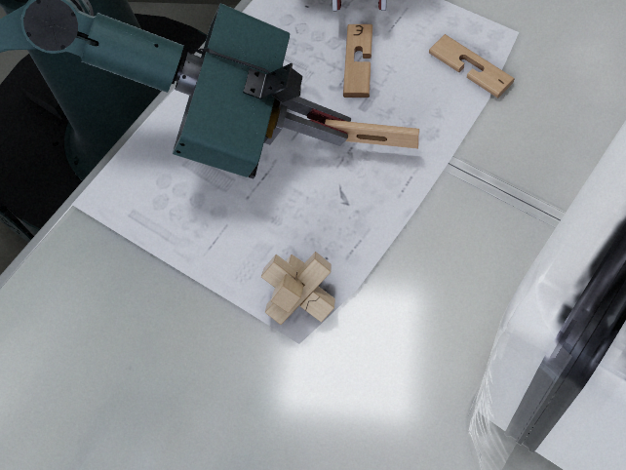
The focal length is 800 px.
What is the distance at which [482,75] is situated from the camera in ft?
2.733

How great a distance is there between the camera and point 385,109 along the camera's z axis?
2.748 feet

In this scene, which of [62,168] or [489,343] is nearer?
[489,343]

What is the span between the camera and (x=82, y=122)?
4.046 ft

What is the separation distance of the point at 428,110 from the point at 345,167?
0.354 feet

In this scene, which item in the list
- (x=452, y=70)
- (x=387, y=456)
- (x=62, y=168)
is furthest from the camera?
(x=62, y=168)

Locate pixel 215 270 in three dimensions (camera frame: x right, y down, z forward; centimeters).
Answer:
(-9.4, 3.4, 77.6)

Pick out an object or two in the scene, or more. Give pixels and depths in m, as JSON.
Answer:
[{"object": "flat slotted wood board", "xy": [384, 137], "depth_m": 0.790}]

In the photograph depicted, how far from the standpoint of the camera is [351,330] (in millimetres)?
740

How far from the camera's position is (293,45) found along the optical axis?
886mm

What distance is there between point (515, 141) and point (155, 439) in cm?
45.0

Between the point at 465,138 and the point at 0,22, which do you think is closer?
the point at 0,22

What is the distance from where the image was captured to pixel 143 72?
2.375 ft

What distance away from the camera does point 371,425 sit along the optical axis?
70.1cm

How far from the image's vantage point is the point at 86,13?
2.442 feet

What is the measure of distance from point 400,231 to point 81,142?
29.06 inches

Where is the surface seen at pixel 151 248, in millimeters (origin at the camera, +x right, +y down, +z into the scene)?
(-159, 13, 793)

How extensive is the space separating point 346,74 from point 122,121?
0.503 metres
